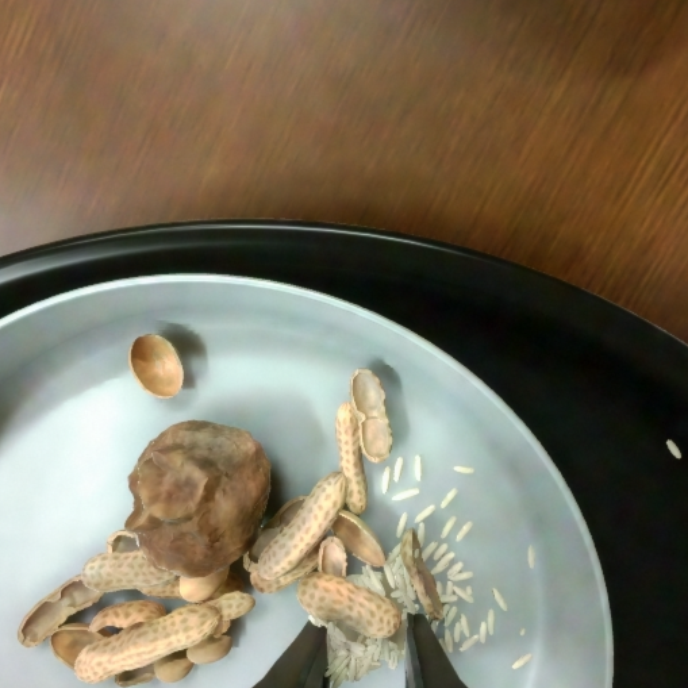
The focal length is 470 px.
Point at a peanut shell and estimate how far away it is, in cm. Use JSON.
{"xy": [69, 604], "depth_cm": 12.5}
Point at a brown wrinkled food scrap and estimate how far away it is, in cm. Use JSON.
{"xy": [206, 494], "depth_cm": 10.3}
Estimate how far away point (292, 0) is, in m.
0.117
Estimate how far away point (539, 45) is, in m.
0.118
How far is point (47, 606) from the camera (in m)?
0.126
